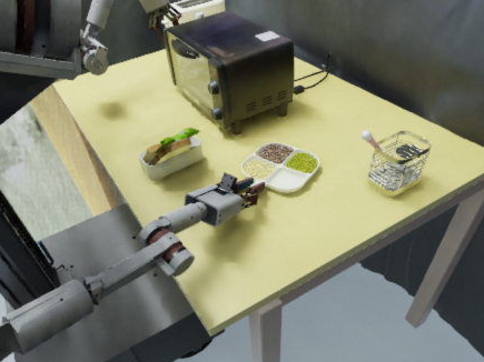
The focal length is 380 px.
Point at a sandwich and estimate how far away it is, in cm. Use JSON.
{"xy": [160, 153], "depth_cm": 88.1}
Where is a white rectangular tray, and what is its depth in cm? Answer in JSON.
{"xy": [180, 161], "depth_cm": 97.3}
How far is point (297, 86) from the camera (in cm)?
121.4
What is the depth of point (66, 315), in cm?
48.1
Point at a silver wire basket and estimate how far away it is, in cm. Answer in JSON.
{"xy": [382, 182], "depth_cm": 83.5}
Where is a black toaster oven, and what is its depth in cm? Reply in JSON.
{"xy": [250, 60], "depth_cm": 96.7}
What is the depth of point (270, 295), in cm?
70.1
